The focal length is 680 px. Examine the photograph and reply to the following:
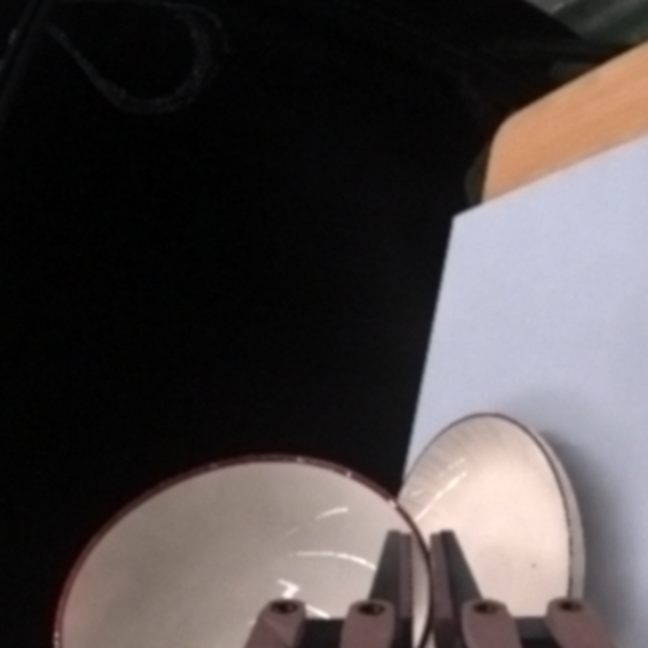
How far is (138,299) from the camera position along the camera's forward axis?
1.259m

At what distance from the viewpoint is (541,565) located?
0.310 m

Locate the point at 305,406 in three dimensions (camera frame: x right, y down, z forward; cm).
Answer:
(-3.9, 16.9, 138.9)

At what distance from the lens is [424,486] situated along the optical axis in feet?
1.357

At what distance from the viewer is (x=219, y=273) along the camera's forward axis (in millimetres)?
1332

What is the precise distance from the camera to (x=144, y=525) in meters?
0.221

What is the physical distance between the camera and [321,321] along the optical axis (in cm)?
145.2

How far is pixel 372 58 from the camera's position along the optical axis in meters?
1.413

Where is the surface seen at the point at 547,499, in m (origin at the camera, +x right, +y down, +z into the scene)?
(0.113, 0.087, 0.321)

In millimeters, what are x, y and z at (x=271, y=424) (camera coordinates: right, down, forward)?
(-106, 198, 1338)

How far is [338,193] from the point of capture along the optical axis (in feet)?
4.969

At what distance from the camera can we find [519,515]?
33.8 cm
